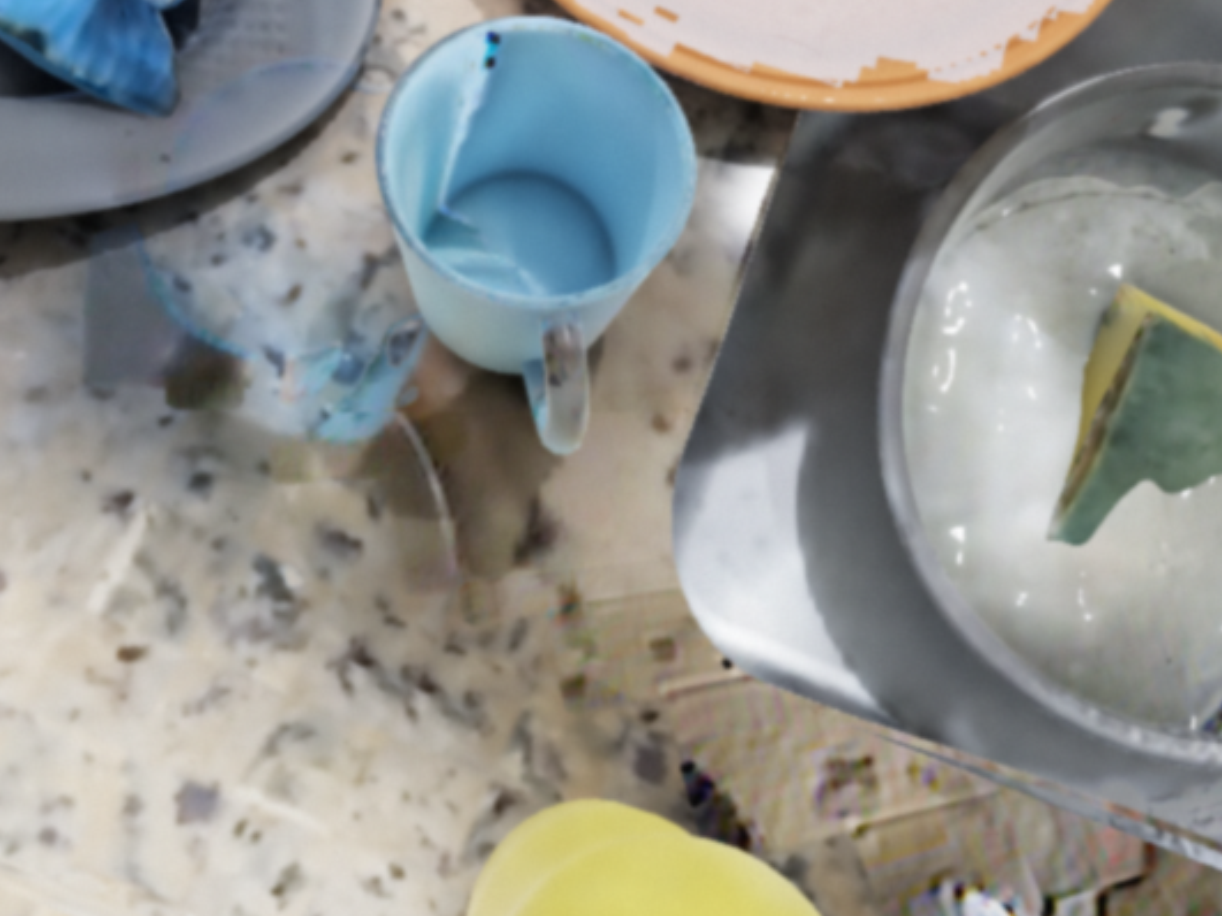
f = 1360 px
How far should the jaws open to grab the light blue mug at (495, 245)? 7.2 cm
